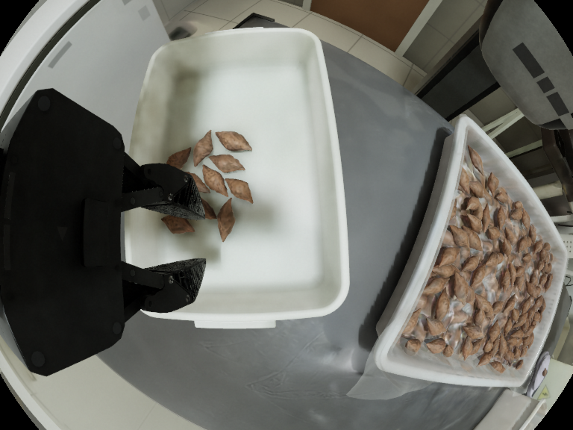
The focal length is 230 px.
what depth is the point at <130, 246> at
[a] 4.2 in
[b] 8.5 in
[b]
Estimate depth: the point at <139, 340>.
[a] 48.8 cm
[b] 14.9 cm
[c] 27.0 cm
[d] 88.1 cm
[c]
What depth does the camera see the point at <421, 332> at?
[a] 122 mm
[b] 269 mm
[b]
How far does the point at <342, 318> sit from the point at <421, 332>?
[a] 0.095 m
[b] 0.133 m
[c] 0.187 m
[b]
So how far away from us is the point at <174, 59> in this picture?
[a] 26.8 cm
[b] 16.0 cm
[a]
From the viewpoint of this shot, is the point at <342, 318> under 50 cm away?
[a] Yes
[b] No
[a]
